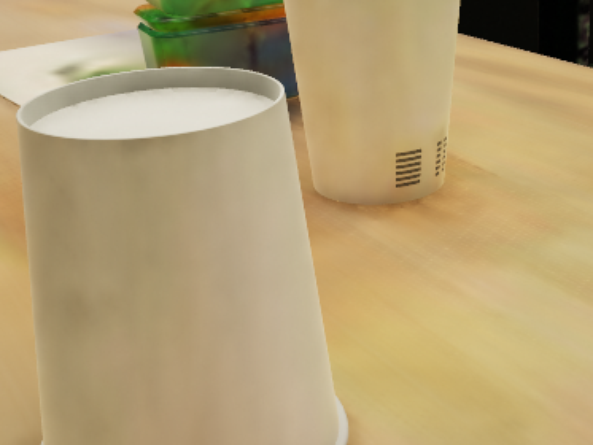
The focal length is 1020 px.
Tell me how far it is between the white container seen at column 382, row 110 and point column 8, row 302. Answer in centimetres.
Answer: 15.0 cm
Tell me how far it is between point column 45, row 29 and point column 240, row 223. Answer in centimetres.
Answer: 62.3 cm
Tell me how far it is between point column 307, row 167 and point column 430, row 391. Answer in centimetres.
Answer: 19.2 cm
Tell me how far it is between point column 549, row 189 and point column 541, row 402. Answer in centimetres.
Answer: 15.8 cm
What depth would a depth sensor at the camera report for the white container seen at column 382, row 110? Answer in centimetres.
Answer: 38.1 cm
